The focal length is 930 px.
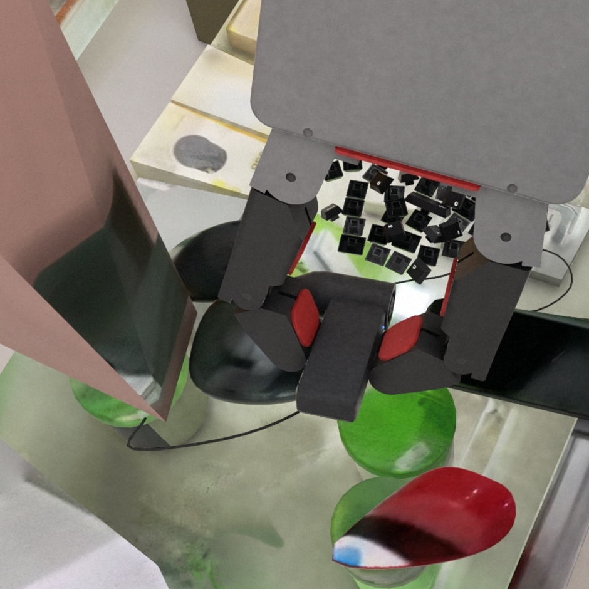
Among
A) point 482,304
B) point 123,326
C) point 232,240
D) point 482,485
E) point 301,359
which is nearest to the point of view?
point 482,304

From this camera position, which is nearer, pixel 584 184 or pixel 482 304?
pixel 584 184

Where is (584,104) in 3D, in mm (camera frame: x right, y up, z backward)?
(136, 89, -439)

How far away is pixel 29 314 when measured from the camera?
0.67 metres

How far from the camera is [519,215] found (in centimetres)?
48.6

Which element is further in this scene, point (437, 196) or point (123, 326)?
point (437, 196)

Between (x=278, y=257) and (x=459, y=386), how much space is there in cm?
27.3

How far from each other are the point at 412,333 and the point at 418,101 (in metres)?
0.17

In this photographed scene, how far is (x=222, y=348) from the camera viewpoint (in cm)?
77.5

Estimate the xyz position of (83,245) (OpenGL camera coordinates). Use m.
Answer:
(-0.135, 0.031, -0.594)

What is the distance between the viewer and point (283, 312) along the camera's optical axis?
0.58 meters

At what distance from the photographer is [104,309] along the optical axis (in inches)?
25.43

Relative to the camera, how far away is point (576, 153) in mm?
454

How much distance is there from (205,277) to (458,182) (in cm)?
37.2

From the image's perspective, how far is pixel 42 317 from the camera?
658mm

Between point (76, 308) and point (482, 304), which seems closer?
point (482, 304)

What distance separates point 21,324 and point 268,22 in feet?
1.17

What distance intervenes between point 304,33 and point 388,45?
0.04 metres

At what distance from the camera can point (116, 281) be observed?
634 millimetres

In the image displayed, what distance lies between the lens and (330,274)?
2.096 ft

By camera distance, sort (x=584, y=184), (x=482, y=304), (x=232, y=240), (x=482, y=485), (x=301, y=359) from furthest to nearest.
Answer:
(x=232, y=240), (x=482, y=485), (x=301, y=359), (x=482, y=304), (x=584, y=184)

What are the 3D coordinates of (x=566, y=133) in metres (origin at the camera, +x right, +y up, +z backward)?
(0.131, 0.078, -0.450)

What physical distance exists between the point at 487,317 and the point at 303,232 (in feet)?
0.39
